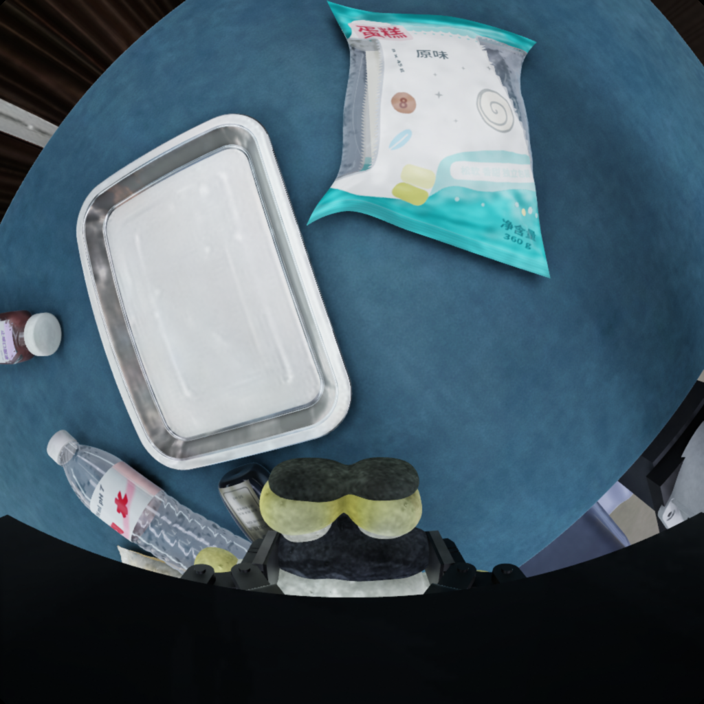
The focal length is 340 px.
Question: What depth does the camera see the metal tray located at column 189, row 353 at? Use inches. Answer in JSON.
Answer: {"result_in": 9.9}

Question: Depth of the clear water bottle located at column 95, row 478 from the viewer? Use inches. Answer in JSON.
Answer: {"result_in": 8.7}

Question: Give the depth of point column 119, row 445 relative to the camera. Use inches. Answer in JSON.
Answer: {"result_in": 10.7}

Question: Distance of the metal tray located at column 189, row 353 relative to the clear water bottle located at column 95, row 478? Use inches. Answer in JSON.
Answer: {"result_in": 5.7}

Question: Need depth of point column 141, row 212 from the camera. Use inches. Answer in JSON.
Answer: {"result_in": 9.2}

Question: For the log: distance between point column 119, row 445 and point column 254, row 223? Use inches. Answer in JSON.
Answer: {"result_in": 9.6}

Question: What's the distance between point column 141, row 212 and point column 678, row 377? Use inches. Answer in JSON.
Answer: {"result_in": 22.1}

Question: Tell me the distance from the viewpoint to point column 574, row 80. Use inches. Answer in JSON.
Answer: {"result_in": 8.1}

